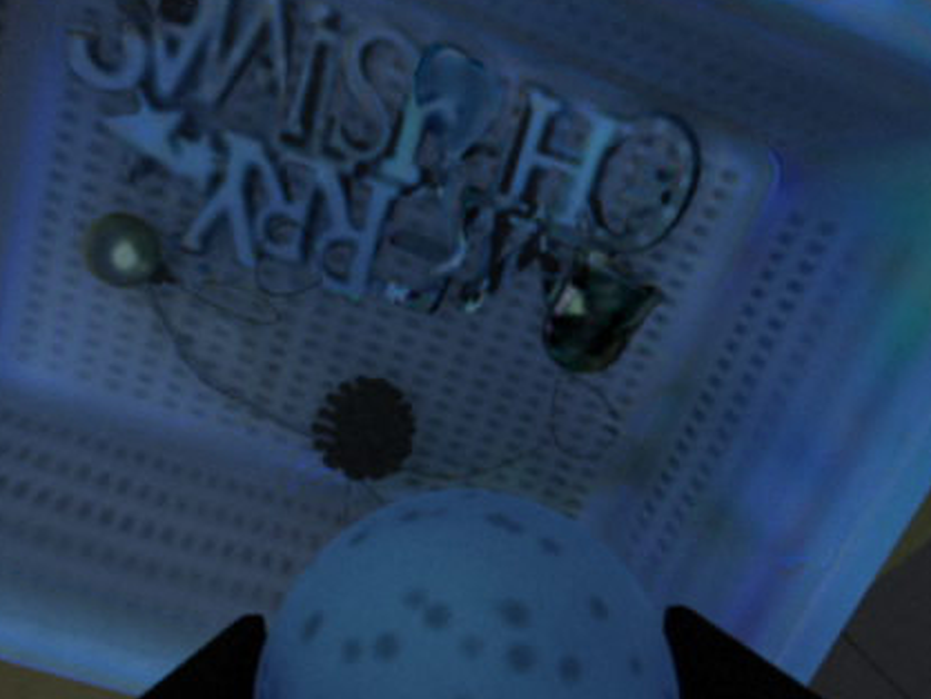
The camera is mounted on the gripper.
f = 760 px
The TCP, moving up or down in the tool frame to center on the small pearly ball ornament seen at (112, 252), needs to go 1.5 centimetres up.
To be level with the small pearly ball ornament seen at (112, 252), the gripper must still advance 17.9 centimetres.
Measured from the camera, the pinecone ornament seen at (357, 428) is 29.0 centimetres away.
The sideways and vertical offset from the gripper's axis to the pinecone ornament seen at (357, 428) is 3.6 centimetres left and 5.1 centimetres down.
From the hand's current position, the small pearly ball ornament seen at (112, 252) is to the left.
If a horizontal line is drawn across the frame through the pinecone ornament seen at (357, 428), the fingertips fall below it.
